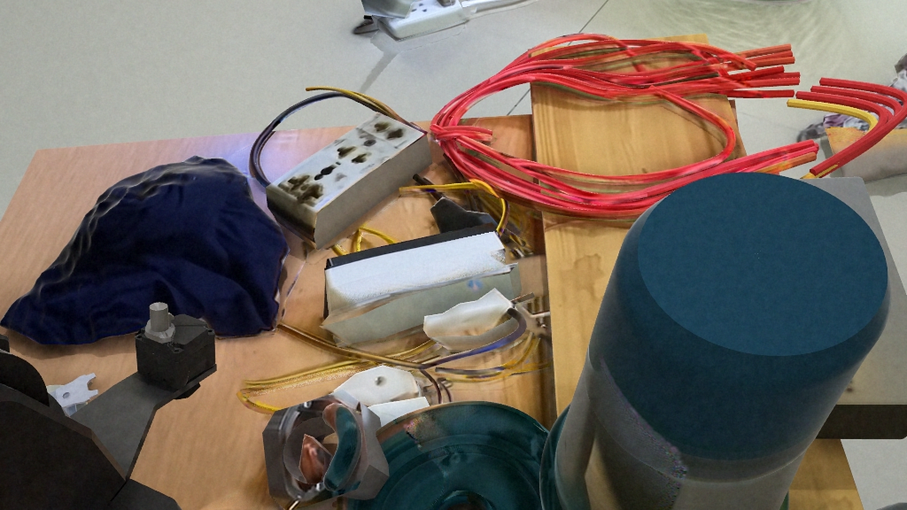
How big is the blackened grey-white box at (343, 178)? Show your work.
Physical size ≈ 11.6 cm
Edge pixels: (282, 225), (412, 127)
Size in the image = √((412 - 282)² + (225 - 127)²) = 163 px
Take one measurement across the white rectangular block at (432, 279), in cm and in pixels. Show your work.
Physical size ≈ 11.2 cm
Edge pixels: (324, 305), (505, 263)
Size in the image = √((505 - 324)² + (305 - 263)²) = 186 px
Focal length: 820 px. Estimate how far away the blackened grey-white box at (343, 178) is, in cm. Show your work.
Depth = focal length × physical size / size in the image = 820 × 11.6 / 163 = 58.4 cm
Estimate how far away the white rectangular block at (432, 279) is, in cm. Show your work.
Depth = focal length × physical size / size in the image = 820 × 11.2 / 186 = 49.4 cm
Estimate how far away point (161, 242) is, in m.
0.515
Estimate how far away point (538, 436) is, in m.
0.418
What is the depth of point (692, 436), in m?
0.270
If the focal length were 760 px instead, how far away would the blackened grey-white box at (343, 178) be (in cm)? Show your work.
Depth = focal length × physical size / size in the image = 760 × 11.6 / 163 = 54.1 cm
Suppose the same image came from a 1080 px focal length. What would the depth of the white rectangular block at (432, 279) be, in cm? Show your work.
Depth = focal length × physical size / size in the image = 1080 × 11.2 / 186 = 65.0 cm
